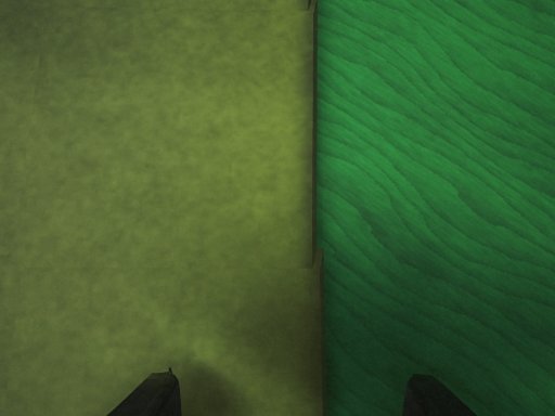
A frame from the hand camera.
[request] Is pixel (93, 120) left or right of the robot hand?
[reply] left
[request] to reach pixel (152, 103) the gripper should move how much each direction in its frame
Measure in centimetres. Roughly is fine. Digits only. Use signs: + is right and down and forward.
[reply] -4, -6, 5
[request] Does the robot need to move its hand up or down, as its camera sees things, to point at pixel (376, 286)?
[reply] up
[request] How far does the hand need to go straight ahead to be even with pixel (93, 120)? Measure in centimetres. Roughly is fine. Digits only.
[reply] 5
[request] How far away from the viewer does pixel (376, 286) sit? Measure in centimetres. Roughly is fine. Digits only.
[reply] 15
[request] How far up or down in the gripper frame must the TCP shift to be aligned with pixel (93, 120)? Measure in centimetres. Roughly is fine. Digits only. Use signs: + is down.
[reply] -5
